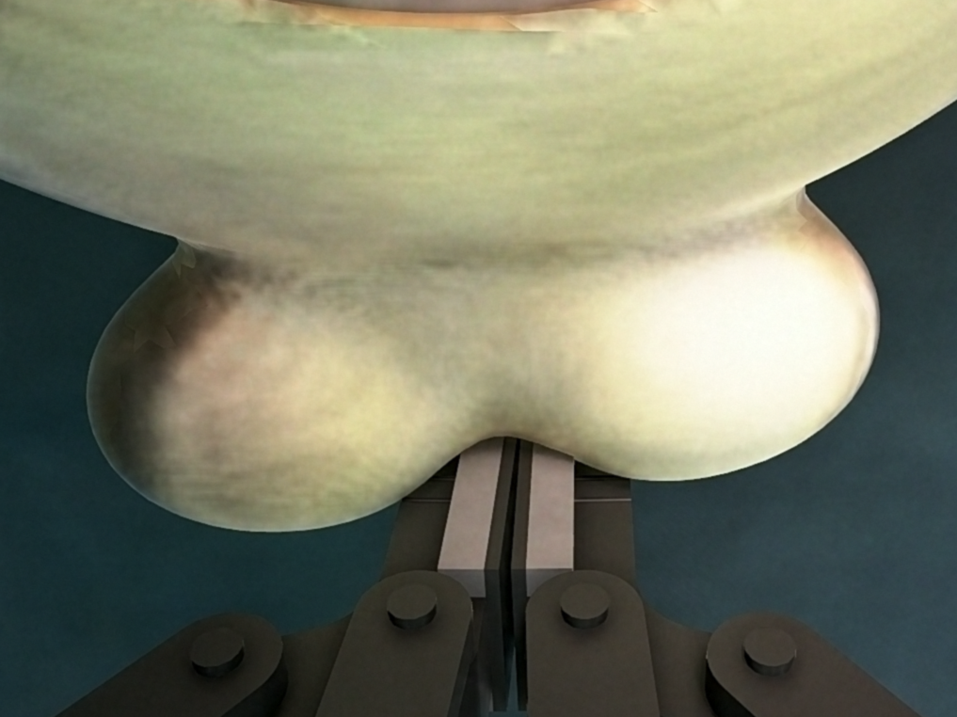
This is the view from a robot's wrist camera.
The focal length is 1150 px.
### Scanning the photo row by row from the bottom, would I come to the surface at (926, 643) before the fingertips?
Yes.

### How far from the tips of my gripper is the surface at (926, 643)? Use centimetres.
Roughly 14.4 cm.

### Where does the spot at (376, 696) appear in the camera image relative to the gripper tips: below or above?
Below.

